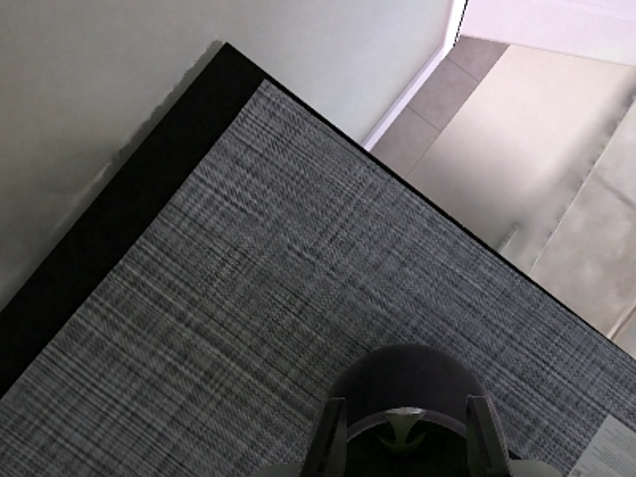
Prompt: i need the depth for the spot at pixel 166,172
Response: It's about 33 centimeters away.

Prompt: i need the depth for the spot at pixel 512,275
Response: It's about 28 centimeters away.

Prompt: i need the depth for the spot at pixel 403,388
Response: It's about 20 centimeters away.

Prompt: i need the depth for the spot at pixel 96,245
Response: It's about 34 centimeters away.

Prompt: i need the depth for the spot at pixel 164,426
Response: It's about 33 centimeters away.

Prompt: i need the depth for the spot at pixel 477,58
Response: It's about 96 centimeters away.

